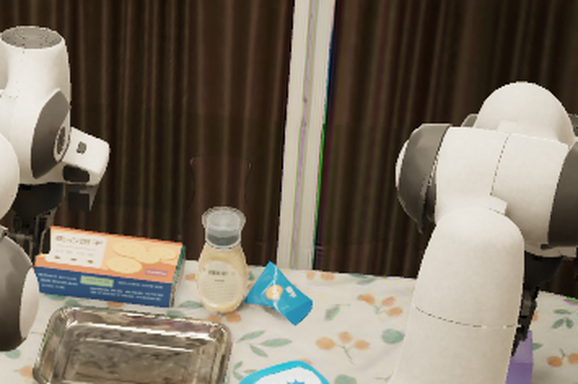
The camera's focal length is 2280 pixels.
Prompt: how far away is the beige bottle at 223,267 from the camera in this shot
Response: 3.13 m

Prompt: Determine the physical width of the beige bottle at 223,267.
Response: 0.07 m

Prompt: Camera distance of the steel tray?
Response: 3.12 m

